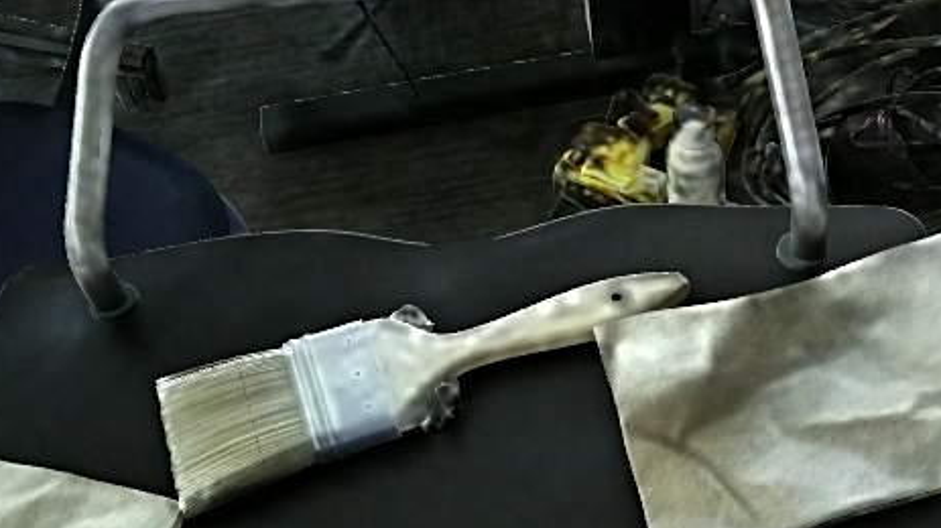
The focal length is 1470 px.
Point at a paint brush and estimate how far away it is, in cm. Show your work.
Position in the image: (399, 376)
Opposite edges: (169, 450), (684, 277)
Apparent size = sqrt((684 - 169)**2 + (450 - 277)**2) = 543 px
Real size ~ 20.7 cm
Distance from the camera = focal length * real size / apparent size = 1470 * 20.7 / 543 = 56.0 cm
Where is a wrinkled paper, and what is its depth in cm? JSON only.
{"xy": [748, 394], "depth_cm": 54.8}
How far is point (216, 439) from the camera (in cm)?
54.2
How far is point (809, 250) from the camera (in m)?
0.586
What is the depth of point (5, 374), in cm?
58.7
